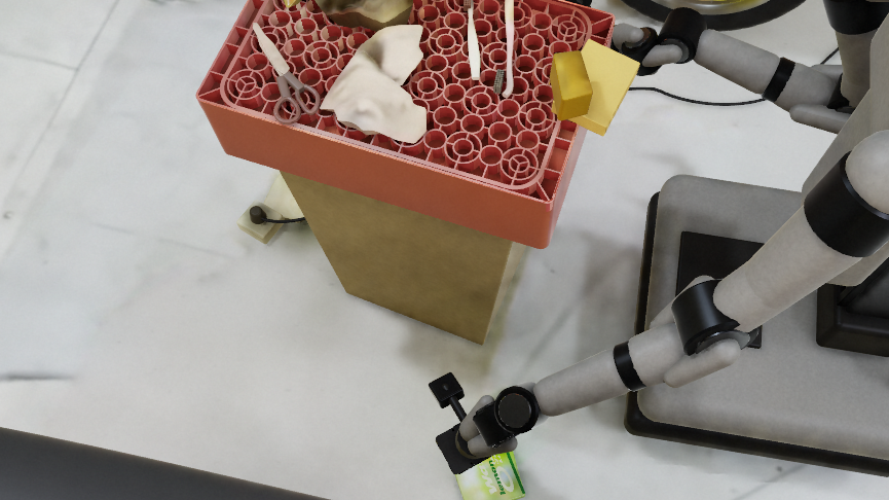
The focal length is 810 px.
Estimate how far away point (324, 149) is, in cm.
101.5
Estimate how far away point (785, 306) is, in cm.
88.3
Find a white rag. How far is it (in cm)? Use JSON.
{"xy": [376, 85], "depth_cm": 99.2}
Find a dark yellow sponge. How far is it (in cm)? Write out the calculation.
Position in the image: (571, 93)
Edges: (564, 52), (577, 116)
Size in pixels = sqrt((577 - 564)^2 + (116 - 52)^2) = 65 px
True size: about 7.5 cm
Distance from the camera = focal length * true size / size in pixels = 810 * 7.5 / 65 = 93.5 cm
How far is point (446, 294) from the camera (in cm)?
140.6
